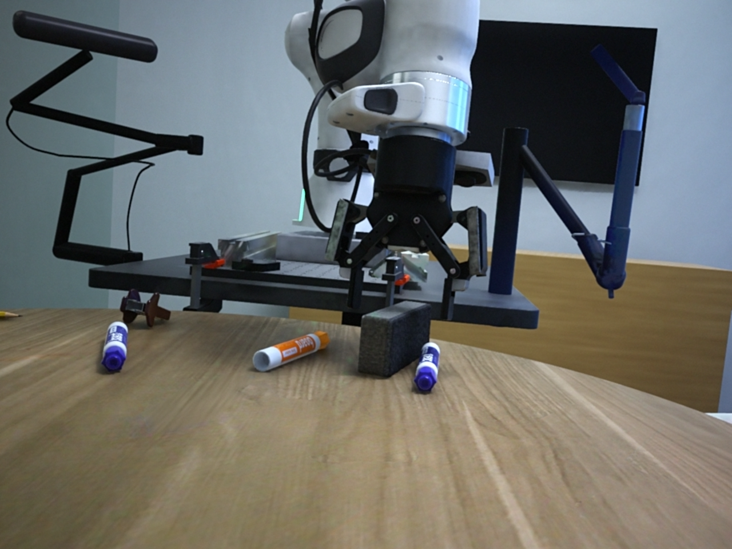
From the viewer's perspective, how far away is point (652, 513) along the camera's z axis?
0.32 meters

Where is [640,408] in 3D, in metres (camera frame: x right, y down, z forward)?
(0.218, 0.107, 0.503)

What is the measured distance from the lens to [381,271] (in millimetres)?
937

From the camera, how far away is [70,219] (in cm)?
106.8

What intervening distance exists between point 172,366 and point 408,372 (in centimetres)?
20.1

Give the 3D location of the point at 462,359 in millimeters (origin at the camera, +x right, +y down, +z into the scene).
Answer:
(96, 85, 626)

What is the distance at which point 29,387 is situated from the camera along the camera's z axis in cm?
43.6

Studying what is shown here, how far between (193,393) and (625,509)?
0.951 feet

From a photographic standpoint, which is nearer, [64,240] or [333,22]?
[333,22]

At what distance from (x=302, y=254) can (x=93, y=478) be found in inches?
31.46

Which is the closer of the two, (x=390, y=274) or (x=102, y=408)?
(x=102, y=408)

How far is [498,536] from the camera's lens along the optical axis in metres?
0.28

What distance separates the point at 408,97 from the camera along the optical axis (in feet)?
1.82

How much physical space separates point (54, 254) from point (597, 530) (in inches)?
41.39

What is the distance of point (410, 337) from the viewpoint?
581mm

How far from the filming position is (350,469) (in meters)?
0.34

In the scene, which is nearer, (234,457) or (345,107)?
(234,457)
